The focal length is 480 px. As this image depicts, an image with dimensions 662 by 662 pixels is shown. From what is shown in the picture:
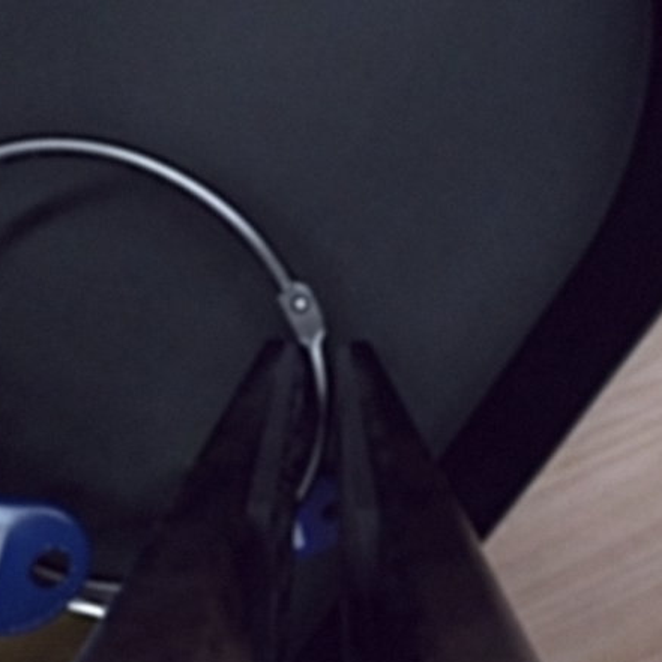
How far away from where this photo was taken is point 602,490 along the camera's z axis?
0.11m

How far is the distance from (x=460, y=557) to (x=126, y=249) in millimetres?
90

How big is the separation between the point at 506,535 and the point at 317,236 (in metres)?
0.09

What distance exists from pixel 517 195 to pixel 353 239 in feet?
0.11

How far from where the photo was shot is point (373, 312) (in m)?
0.10

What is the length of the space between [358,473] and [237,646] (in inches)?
0.69

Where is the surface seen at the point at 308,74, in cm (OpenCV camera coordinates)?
(-0.4, -4.8, 9.3)

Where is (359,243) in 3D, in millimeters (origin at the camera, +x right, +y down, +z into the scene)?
(7, -17, 99)

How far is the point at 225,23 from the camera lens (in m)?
0.09

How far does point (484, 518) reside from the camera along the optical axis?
83 millimetres

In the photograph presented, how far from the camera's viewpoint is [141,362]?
0.10 metres

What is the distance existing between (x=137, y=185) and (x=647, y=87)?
0.10 m

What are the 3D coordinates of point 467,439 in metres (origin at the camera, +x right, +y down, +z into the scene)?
(0.031, 0.024, 0.103)

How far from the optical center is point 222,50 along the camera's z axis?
3.64 inches

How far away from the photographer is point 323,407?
87 millimetres

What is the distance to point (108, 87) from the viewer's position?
94 millimetres

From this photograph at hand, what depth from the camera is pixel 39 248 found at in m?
0.10
